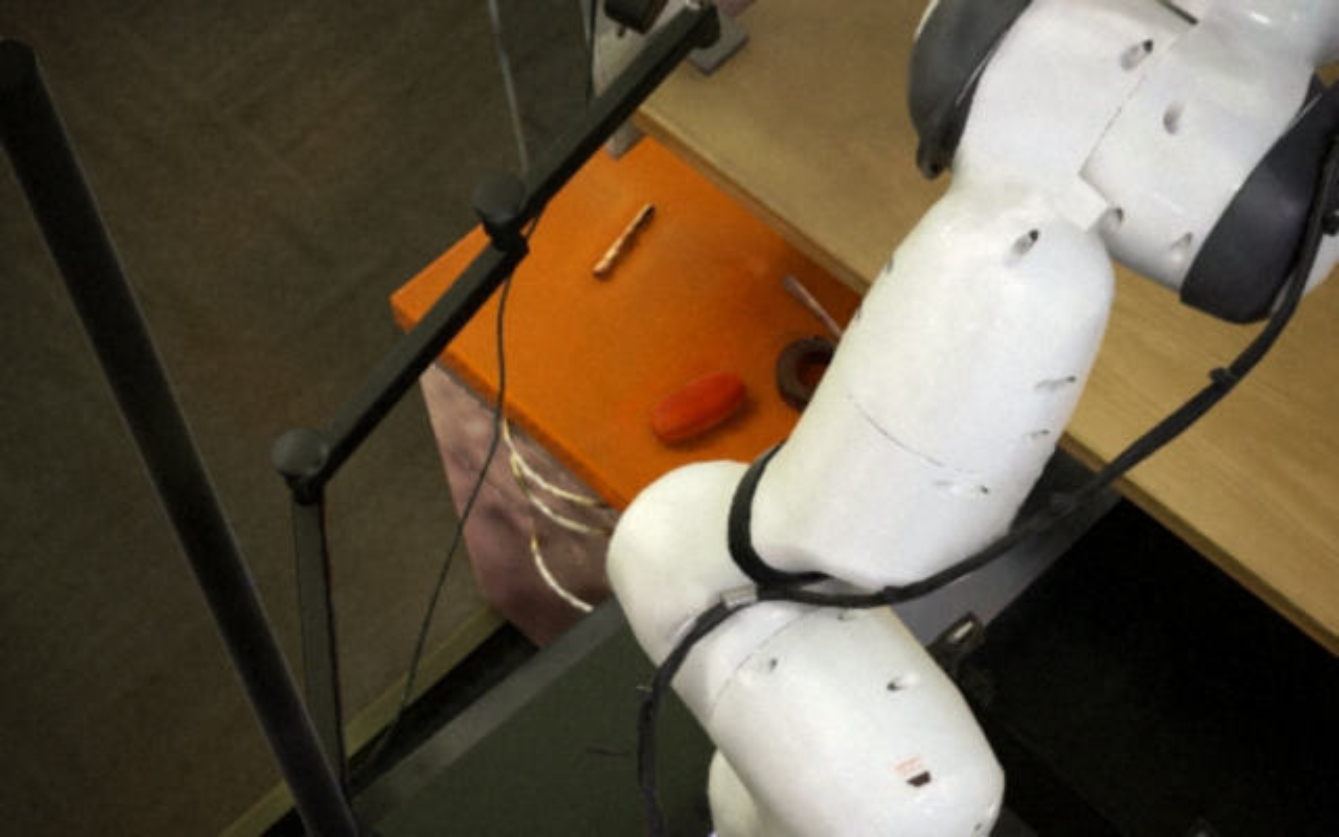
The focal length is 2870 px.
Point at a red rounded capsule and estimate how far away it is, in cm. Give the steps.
Pixel: (699, 406)
Edges: (651, 429), (744, 383)
Size in pixels = sqrt((744 - 651)**2 + (429 - 383)**2) = 104 px
Real size ~ 8.6 cm
Depth = focal length * real size / size in pixels = 2870 * 8.6 / 104 = 237.3 cm
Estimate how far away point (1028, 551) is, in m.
2.776
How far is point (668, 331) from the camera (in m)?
2.403
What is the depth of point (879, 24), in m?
2.278
